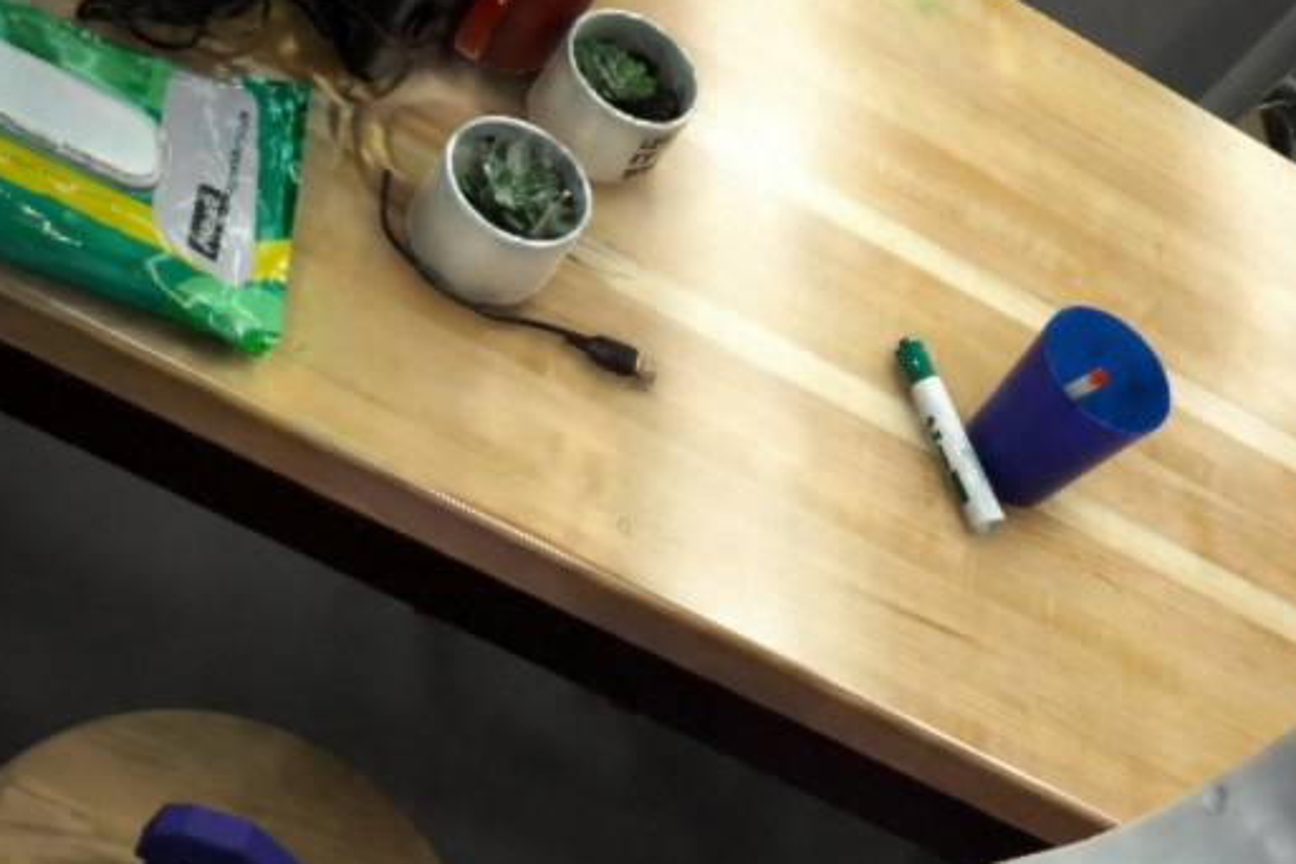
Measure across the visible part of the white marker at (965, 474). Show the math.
Real size: about 9.3 cm
Edges: (922, 379), (991, 530)
Apparent size = sqrt((991 - 922)^2 + (530 - 379)^2) = 166 px
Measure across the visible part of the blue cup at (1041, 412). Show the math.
Real size: about 11.1 cm
Edges: (975, 456), (1148, 343)
Apparent size = sqrt((1148 - 975)^2 + (456 - 343)^2) = 207 px
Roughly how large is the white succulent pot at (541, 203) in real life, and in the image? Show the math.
Real size: about 9.6 cm
Edges: (447, 287), (550, 133)
Apparent size = sqrt((550 - 447)^2 + (287 - 133)^2) = 185 px
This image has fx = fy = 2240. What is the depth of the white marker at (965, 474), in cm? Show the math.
Depth = focal length * real size / apparent size = 2240 * 9.3 / 166 = 125.5 cm
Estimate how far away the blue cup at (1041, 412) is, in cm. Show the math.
Depth = focal length * real size / apparent size = 2240 * 11.1 / 207 = 120.1 cm
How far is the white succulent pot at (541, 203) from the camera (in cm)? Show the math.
Depth = focal length * real size / apparent size = 2240 * 9.6 / 185 = 116.2 cm
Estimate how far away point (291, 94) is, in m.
1.12
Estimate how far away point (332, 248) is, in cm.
111.9
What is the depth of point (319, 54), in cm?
117.9
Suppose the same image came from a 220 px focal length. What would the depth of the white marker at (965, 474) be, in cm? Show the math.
Depth = focal length * real size / apparent size = 220 * 9.3 / 166 = 12.3 cm
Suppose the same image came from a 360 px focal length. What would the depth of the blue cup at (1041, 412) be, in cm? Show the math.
Depth = focal length * real size / apparent size = 360 * 11.1 / 207 = 19.3 cm
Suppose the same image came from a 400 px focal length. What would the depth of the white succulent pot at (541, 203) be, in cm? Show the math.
Depth = focal length * real size / apparent size = 400 * 9.6 / 185 = 20.8 cm
